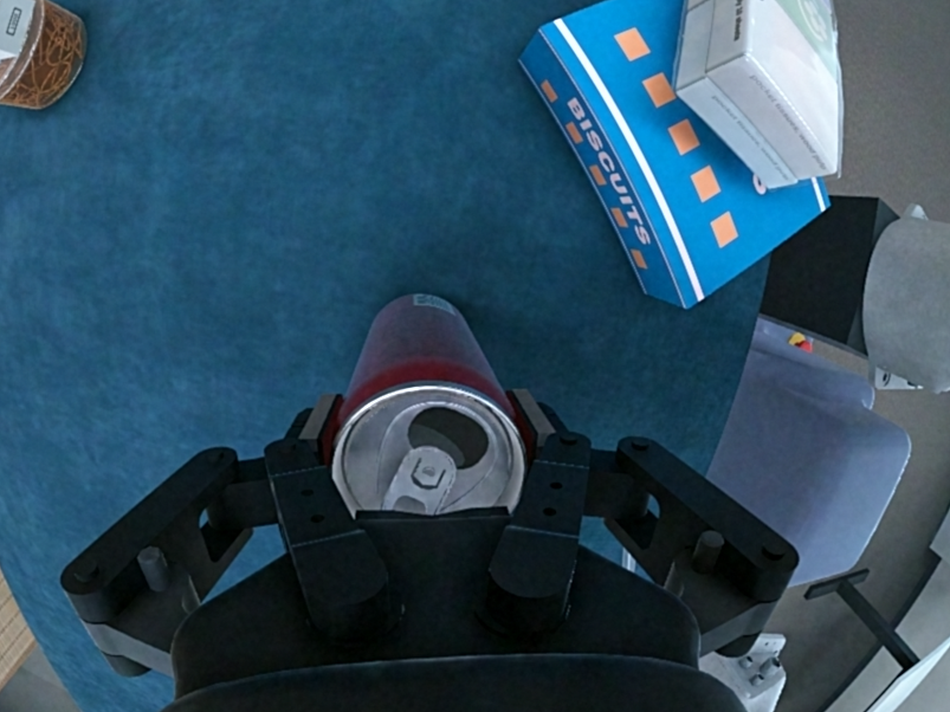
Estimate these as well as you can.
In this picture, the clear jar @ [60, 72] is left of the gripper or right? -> left
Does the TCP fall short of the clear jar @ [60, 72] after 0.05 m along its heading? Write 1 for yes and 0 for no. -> 1
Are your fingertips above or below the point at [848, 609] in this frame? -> above
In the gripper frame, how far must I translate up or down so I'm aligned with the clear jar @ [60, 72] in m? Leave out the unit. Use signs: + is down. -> -0.190
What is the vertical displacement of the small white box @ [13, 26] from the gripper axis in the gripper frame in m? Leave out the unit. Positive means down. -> -0.205
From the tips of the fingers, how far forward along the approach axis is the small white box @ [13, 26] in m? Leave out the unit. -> 0.043
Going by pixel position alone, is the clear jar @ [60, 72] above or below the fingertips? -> above
